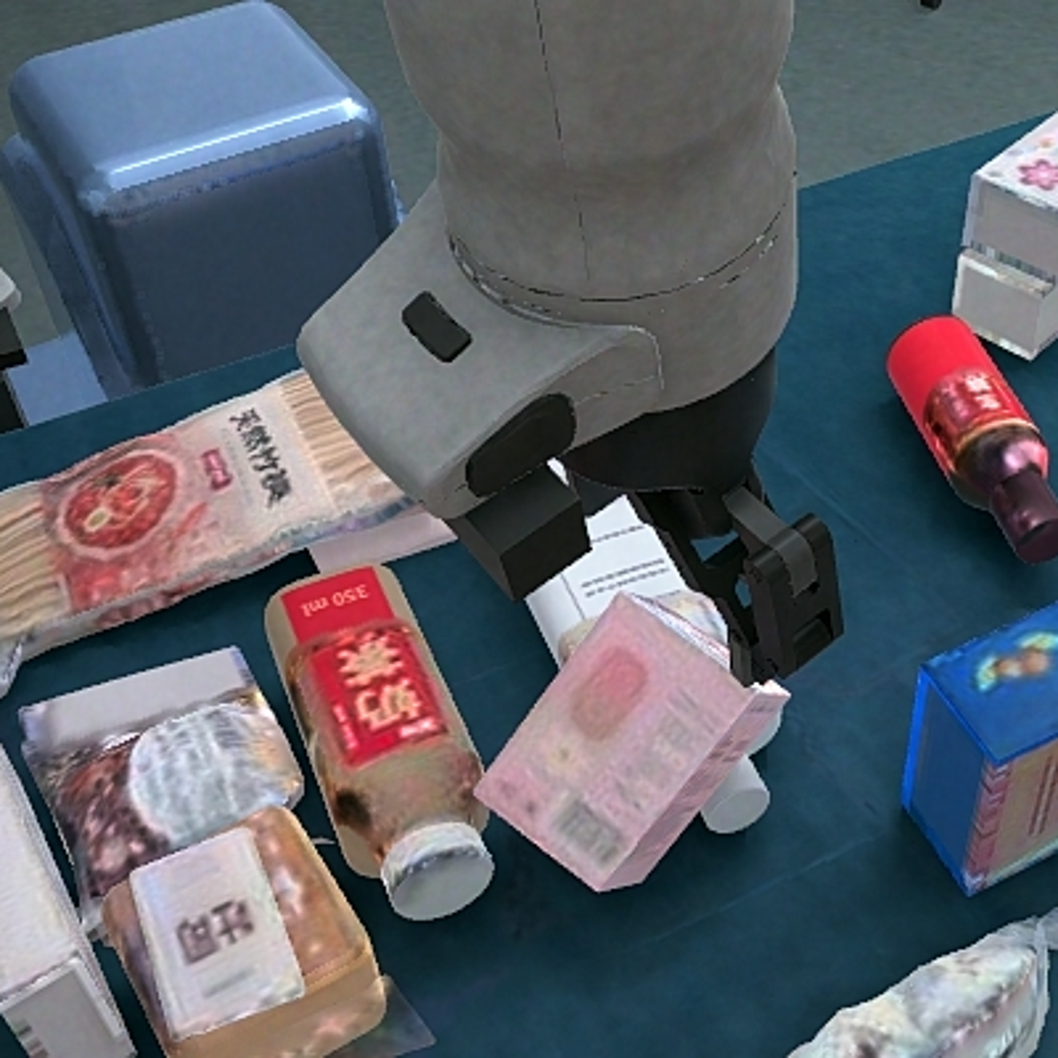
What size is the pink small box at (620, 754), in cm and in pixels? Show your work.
Actual size ≈ 10.1 cm
Endpoints: (547, 852), (708, 637)
Apparent size = √((708 - 547)² + (852 - 637)²) = 269 px
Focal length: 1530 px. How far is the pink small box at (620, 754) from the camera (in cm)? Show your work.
Distance = focal length × actual size / apparent size = 1530 × 10.1 / 269 = 57.4 cm
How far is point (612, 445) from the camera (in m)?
0.416
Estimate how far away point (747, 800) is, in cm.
61.1
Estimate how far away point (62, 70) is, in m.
1.036
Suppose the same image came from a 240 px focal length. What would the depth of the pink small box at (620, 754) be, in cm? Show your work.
Distance = focal length × actual size / apparent size = 240 × 10.1 / 269 = 9.0 cm
